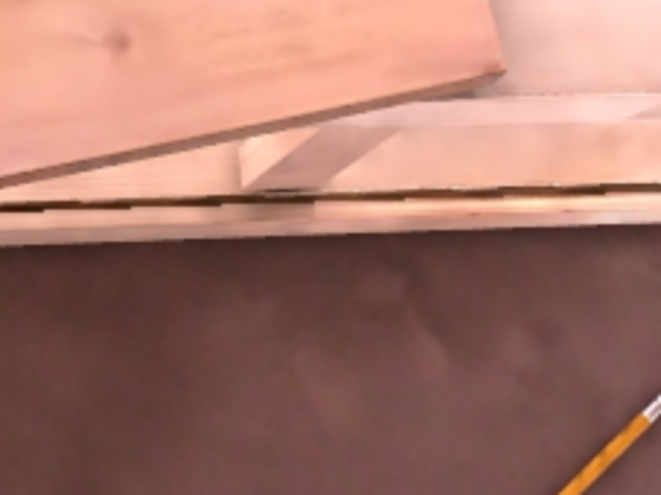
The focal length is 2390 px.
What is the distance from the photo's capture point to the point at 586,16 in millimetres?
927

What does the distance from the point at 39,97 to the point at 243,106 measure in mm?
74

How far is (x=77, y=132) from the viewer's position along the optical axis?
33.06 inches

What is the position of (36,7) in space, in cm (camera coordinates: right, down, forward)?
(-10.5, -8.6, 84.6)

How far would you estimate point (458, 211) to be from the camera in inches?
46.42

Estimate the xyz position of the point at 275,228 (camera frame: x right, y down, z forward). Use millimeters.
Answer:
(-27, -9, 1173)

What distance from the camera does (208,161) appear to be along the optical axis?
114.8cm

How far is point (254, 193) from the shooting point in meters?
1.152

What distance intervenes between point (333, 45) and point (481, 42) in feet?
0.188

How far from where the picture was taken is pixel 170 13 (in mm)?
860

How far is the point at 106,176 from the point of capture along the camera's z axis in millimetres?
1133

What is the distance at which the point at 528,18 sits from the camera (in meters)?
0.920

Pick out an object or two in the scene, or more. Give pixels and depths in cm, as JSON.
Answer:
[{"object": "yellow pencil", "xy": [598, 464], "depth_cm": 122.1}]
